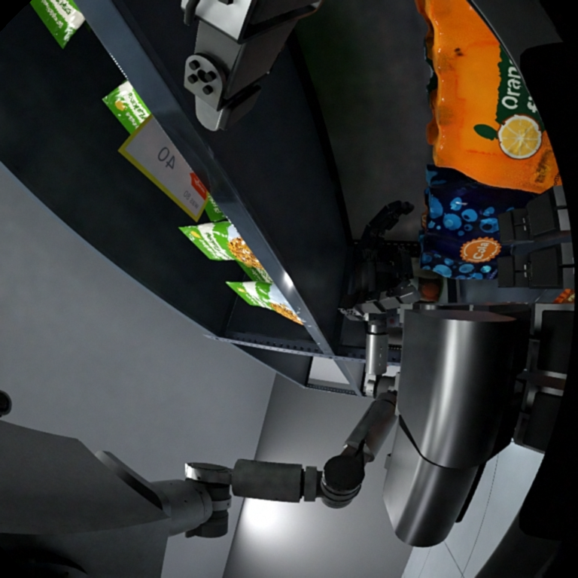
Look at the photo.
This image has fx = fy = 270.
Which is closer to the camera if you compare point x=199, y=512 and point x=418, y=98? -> Point x=199, y=512.
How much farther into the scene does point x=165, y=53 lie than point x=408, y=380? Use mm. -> Estimated 98 millimetres.
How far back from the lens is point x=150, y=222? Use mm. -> Depth: 584 millimetres.
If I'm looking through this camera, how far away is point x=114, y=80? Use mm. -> 384 millimetres or so.
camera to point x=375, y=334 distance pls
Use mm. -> About 568 millimetres.
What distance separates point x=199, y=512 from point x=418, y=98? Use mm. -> It comes to 869 millimetres.
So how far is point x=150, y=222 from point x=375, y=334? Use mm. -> Estimated: 596 millimetres.
